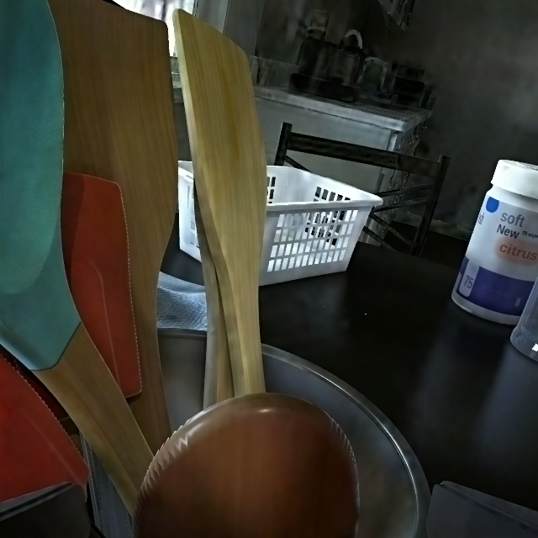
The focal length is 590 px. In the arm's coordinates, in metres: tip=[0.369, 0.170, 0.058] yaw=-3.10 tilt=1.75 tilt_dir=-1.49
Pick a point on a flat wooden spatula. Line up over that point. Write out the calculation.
Flat wooden spatula: at (228, 203)
Where the gripper would land: below the picture
Offset right in the picture ≈ -0.017 m
Offset up in the picture ≈ 0.142 m
Picture right, in the arm's axes = (cos(yaw), sin(yaw)) = (cos(-3.10), sin(-3.10)) = (-0.999, -0.042)
Picture up, in the arm's axes = (-sin(yaw), cos(yaw)) = (0.042, -0.999)
Move = offset right * picture right + offset up * picture up = -0.017 * (-0.999, -0.042) + 0.142 * (0.042, -0.999) = (0.023, -0.141) m
Goal = tip + move = (0.369, 0.170) + (0.023, -0.141) = (0.392, 0.029) m
Length of the move = sqrt(0.023^2 + (-0.141)^2) = 0.143 m
Lined up to begin with (within 0.02 m)? 0.143 >= 0.02, so no
